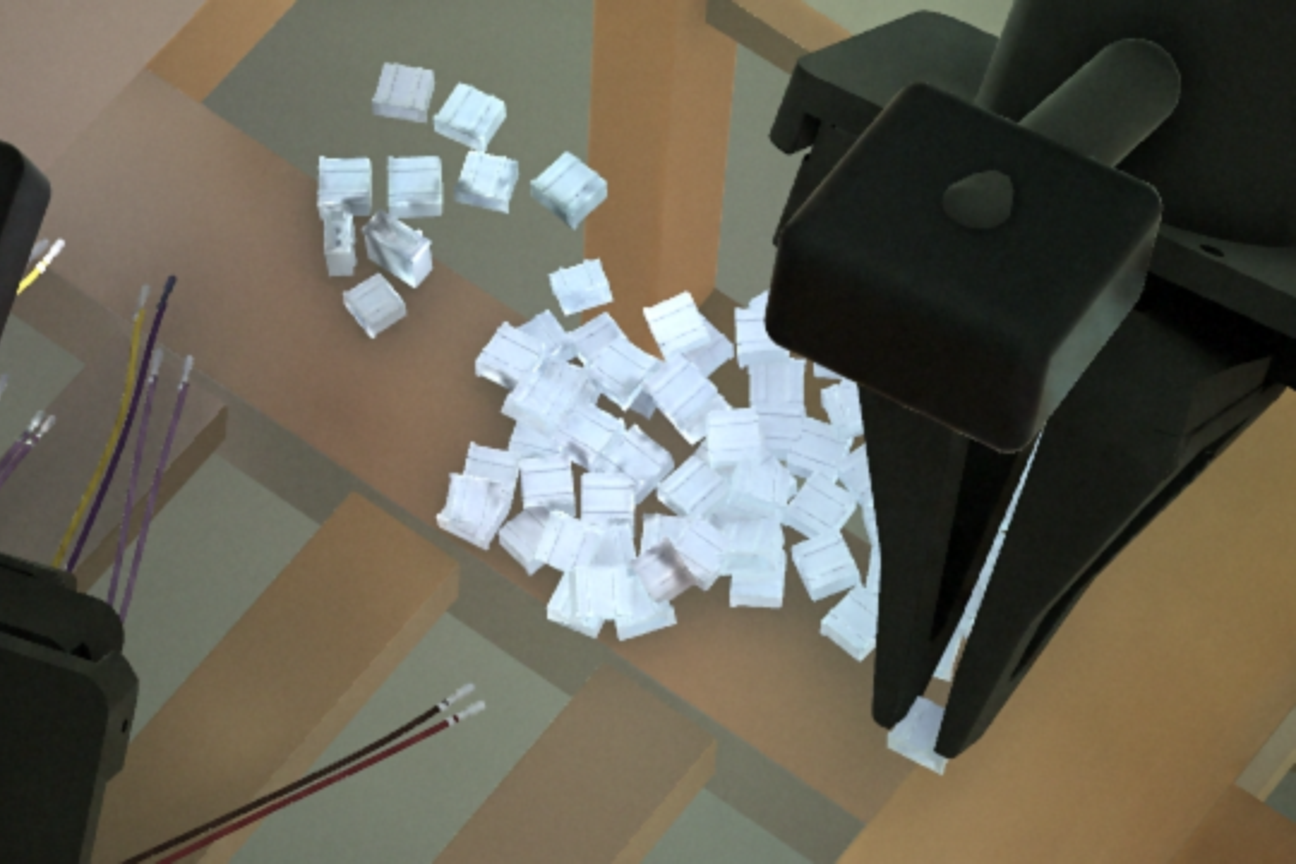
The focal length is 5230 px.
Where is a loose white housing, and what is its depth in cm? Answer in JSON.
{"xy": [339, 265], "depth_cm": 94.9}
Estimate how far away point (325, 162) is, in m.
0.959
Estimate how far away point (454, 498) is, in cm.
91.8
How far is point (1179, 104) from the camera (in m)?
0.776
